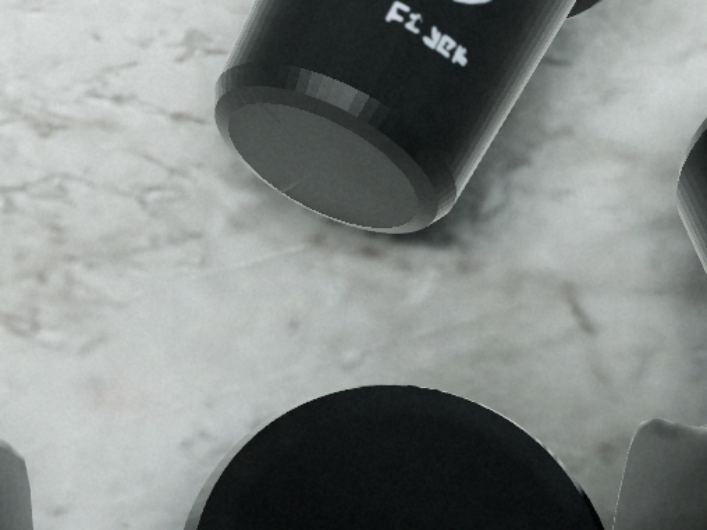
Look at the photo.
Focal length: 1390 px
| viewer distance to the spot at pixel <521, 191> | 15 cm |
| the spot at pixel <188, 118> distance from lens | 15 cm |
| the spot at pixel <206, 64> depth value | 15 cm |
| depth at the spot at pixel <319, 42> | 12 cm |
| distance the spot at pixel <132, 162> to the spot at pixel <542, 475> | 8 cm |
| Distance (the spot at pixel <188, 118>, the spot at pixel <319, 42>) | 3 cm |
